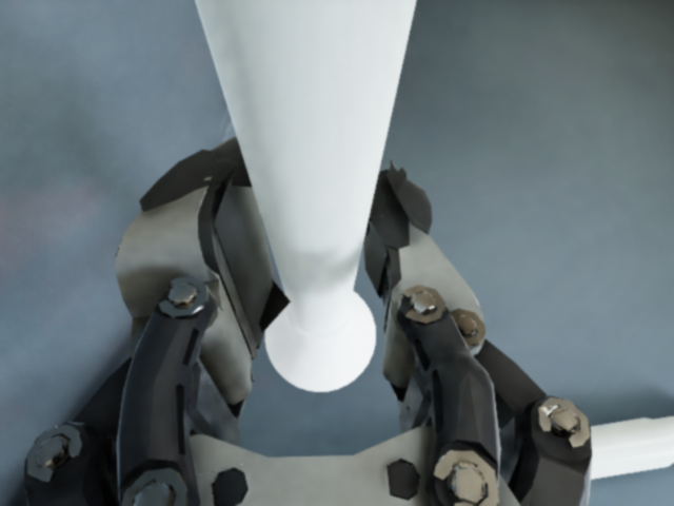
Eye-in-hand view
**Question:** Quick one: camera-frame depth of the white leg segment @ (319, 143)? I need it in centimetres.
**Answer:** 5.9 cm

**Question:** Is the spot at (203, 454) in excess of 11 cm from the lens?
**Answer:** no

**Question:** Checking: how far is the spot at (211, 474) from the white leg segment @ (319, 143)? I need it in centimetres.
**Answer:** 5.2 cm

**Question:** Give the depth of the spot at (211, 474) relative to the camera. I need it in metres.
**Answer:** 0.064 m

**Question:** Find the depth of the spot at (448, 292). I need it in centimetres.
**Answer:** 9.6 cm

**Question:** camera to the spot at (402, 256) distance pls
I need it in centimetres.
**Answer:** 10.1 cm

